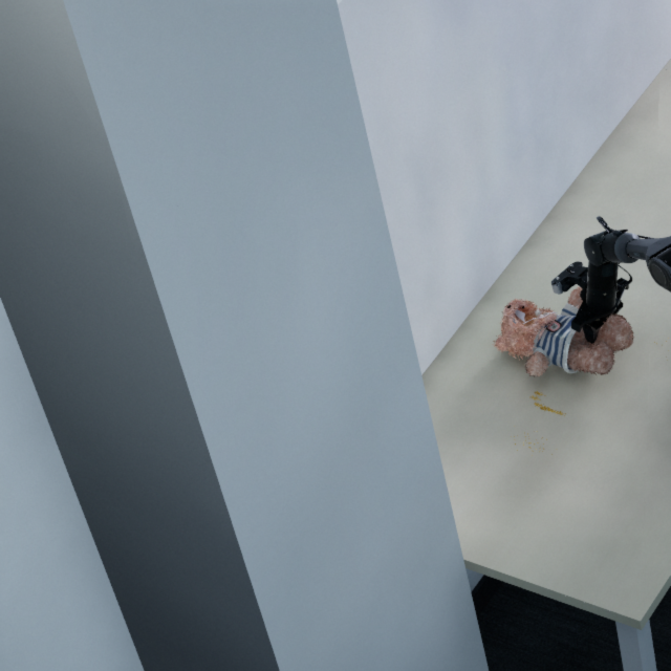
Which lies at the greater depth: the point at [282, 60] or the teddy bear at [550, 344]?
the teddy bear at [550, 344]
I want to know how far the point at [295, 102] is from the camera. Round it.
about 3.3 meters
depth of the point at [380, 384]
Round it.
about 3.8 meters
I'm trying to tell which is farther from the camera, the point at [18, 46] or the point at [670, 303].
the point at [670, 303]
Say the depth of the point at [24, 495]. Round it.
about 3.6 meters
